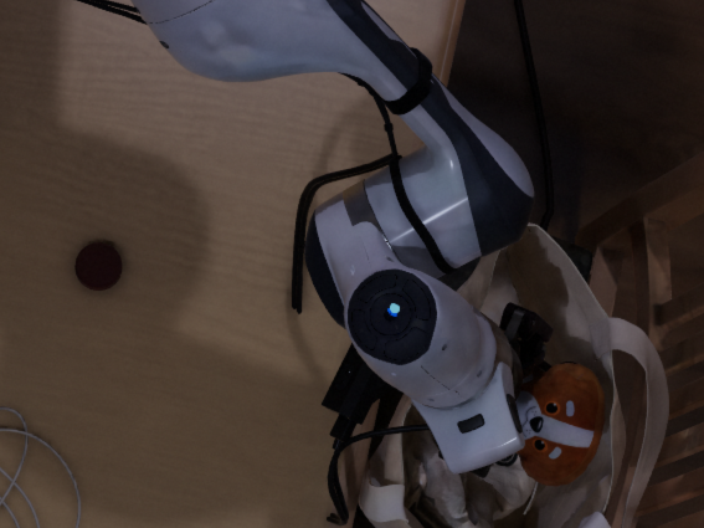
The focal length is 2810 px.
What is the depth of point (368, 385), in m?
2.278
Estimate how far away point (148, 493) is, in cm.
238.3
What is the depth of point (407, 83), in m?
2.116
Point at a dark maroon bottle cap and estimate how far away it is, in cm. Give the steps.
Pixel: (103, 264)
Edges: (98, 242), (98, 290)
Size in the image = 290 - 242 = 48 px
Real size ≈ 4.2 cm
Depth = focal length × real size / size in the image = 2810 × 4.2 / 48 = 245.9 cm
